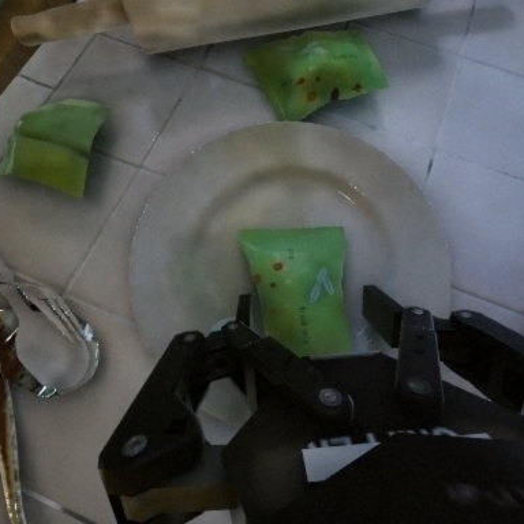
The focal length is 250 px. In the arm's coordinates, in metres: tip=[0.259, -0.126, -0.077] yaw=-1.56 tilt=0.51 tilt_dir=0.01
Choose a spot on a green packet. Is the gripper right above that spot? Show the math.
Green packet: pixel (62, 143)
Spot straight below the gripper: (304, 299)
Gap right in the image ≈ -0.168 m
Gap up in the image ≈ 0.126 m
Image right, in the arm's axes = (cos(yaw), sin(yaw)) = (cos(-1.56), sin(-1.56)) = (0.011, -1.000)
Image up, in the arm's axes = (-sin(yaw), cos(yaw)) = (1.000, 0.011)
Move = gap right · image right + gap up · image up = -0.168 · (0.011, -1.000) + 0.126 · (1.000, 0.011) = (0.124, 0.169) m
New position = tip + move = (0.259, -0.126) + (0.124, 0.169) = (0.383, 0.043) m
Length of the move = √(0.124² + 0.169²) = 0.210 m
Lined up (within 0.02 m)? 0.210 ≥ 0.02, so no
